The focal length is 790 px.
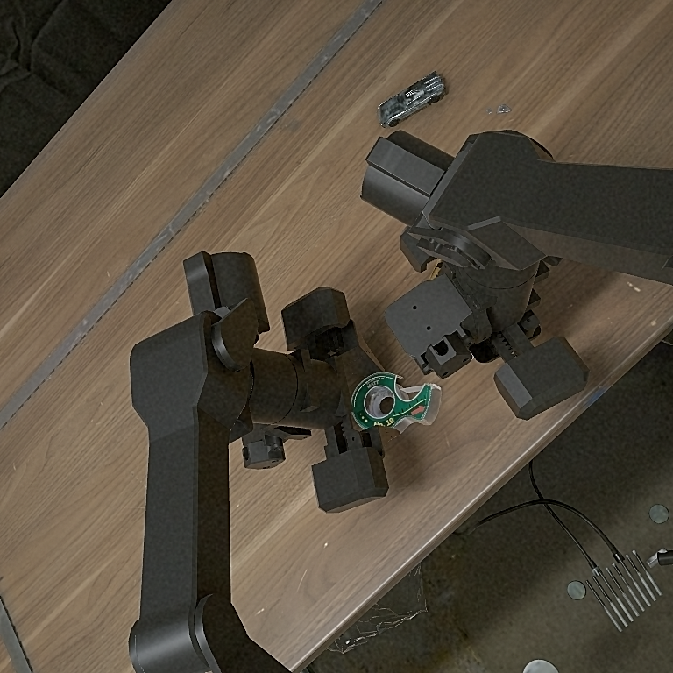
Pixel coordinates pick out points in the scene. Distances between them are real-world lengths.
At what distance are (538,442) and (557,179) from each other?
33.6 centimetres

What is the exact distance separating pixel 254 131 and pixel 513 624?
1053 mm

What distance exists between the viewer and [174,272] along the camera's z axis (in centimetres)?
90.6

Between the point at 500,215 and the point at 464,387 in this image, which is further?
the point at 464,387

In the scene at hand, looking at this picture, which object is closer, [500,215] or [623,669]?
[500,215]

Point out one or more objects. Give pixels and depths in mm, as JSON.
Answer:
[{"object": "grey tape strip", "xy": [366, 8], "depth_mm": 875}, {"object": "green tape dispenser", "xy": [428, 394], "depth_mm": 708}, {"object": "dark grey toy car", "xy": [411, 101], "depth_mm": 801}]

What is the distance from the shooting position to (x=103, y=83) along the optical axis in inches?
40.96

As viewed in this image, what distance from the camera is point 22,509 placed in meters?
0.918

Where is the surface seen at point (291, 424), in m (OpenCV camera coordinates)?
(-0.036, 0.069, 0.624)

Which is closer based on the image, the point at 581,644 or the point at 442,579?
the point at 581,644

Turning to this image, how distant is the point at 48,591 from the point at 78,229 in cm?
43.3

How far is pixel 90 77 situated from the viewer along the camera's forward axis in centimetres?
108.9

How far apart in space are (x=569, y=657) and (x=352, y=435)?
100.6 centimetres

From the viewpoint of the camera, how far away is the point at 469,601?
5.001ft

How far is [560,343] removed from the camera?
589 millimetres

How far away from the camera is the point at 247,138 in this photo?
90.4 cm

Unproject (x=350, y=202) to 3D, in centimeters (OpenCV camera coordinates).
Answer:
(1.5, -13.9, 82.3)

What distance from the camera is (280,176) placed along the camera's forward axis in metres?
0.872
